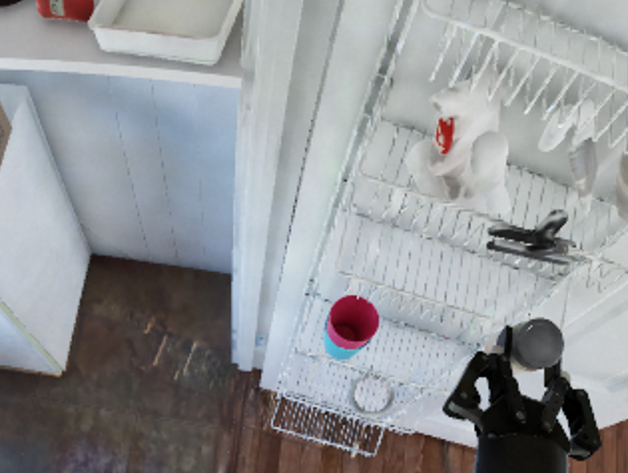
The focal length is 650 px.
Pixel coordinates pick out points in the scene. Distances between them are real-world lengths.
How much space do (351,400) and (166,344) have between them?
2.253 ft

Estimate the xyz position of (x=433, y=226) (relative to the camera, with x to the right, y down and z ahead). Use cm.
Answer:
(15.0, -1.4, 81.3)

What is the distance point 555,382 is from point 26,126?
111.5 cm

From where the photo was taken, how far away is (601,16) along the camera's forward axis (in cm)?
46.6

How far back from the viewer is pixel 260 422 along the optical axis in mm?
1735

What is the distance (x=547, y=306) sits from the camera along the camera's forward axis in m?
0.899

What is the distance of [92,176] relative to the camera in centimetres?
150.0

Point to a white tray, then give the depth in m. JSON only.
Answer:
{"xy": [198, 8], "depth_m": 0.756}

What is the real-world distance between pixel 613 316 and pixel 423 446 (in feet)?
3.340

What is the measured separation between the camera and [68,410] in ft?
5.488

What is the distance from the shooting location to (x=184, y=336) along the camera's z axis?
71.57 inches

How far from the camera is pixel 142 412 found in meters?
1.702

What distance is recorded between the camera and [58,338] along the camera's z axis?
163.9 cm

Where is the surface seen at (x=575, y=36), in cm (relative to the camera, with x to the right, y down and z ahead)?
(20.9, -17.0, 49.3)
